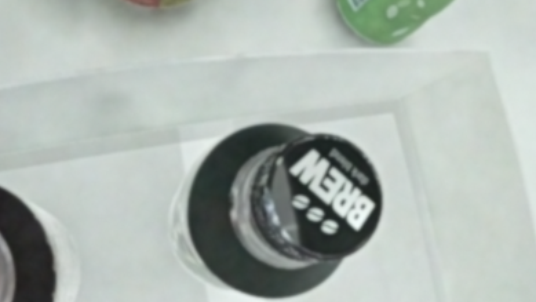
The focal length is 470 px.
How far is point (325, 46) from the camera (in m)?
0.302
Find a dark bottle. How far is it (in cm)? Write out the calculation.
Pixel: (244, 257)
Endpoints: (227, 136), (270, 299)
Apparent size = √((270 - 227)² + (299 - 136)²) = 169 px
Real size ≈ 5.9 cm
Distance = focal length · real size / apparent size = 470 · 5.9 / 169 = 16.4 cm
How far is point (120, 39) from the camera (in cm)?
25.9
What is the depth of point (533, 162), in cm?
34.7
